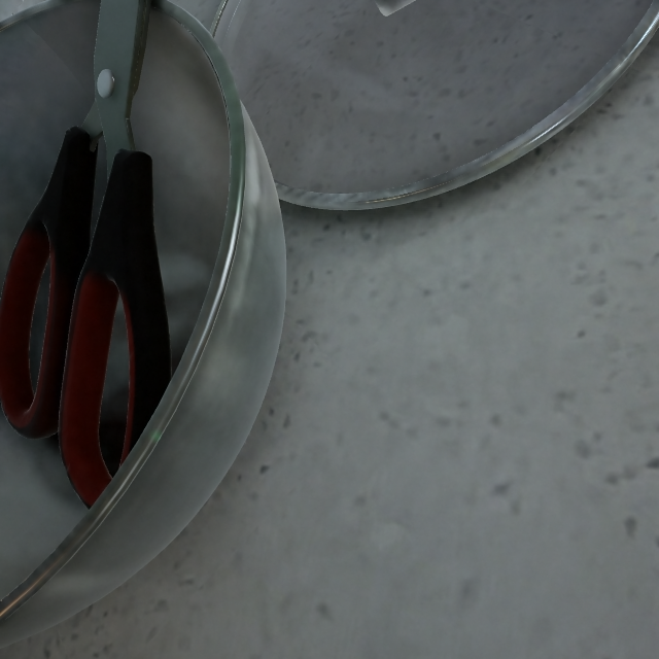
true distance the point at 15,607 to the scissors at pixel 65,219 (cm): 12
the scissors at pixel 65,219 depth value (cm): 22
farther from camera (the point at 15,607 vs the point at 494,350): point at 494,350
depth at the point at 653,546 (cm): 16
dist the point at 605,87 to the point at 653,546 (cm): 12
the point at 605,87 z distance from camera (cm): 20
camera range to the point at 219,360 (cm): 15
